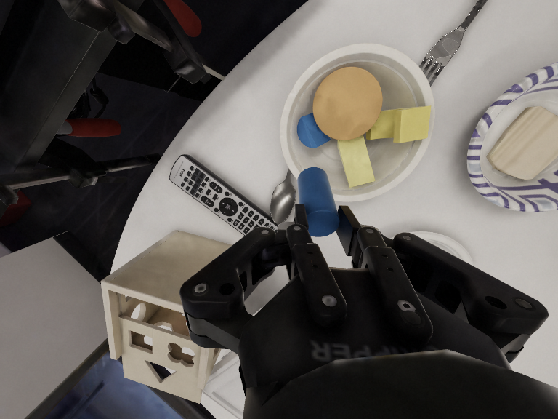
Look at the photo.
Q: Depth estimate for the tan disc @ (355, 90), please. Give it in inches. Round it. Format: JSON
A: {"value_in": 9}
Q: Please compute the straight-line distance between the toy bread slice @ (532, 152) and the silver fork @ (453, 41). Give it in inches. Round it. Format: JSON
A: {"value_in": 6}
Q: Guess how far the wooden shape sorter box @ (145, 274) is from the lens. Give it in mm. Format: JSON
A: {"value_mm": 272}
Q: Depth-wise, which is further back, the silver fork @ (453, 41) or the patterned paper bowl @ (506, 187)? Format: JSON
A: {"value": "patterned paper bowl"}
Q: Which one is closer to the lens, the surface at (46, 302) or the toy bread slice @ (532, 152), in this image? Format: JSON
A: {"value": "toy bread slice @ (532, 152)"}
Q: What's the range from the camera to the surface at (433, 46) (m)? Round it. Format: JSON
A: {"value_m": 0.23}
